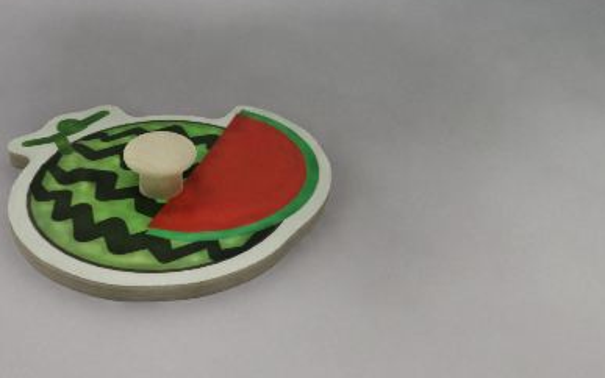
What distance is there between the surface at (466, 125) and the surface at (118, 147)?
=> around 0.085 metres
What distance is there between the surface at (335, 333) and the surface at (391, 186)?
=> around 0.044 metres
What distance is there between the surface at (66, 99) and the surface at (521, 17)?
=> around 0.160 metres
